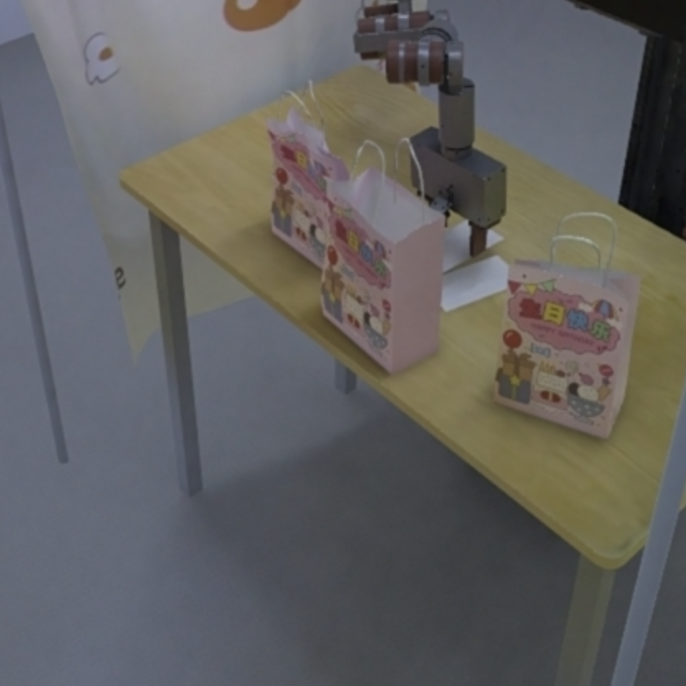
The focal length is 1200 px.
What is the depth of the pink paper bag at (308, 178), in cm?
176.2
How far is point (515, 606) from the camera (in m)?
2.15
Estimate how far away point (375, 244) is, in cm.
147.4
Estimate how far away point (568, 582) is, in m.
2.19
